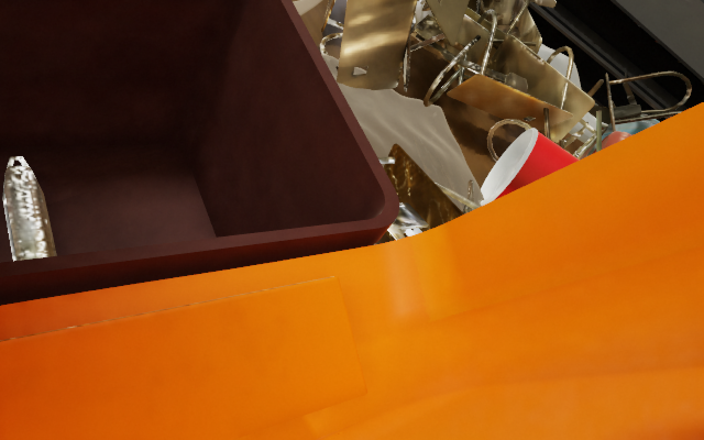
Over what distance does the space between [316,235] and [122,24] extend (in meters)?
0.166

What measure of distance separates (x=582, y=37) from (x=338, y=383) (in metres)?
0.598

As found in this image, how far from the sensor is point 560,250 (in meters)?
0.152

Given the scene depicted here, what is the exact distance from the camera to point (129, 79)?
302 mm

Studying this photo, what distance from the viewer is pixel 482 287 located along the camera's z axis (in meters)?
0.173

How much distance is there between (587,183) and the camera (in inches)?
5.91

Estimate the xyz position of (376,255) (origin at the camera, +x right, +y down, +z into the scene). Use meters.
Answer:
(0.008, 0.012, 0.198)

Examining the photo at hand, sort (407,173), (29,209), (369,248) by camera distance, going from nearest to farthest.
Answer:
(369,248)
(29,209)
(407,173)

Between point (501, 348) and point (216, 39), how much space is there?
22.7 centimetres

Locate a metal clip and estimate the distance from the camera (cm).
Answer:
(374,23), 42.4 cm

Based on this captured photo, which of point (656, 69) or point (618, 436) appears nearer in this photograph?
point (618, 436)

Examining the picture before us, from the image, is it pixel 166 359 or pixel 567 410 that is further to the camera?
pixel 166 359

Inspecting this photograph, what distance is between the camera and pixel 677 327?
11.3 centimetres

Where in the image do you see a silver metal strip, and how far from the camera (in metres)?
(24, 191), 0.285 metres

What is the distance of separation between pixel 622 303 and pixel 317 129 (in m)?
0.149

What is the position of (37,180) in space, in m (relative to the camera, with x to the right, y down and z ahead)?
(-0.162, -0.020, 0.297)

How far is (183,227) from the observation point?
1.046ft

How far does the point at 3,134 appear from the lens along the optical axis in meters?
0.294

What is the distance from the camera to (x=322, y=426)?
0.458 ft
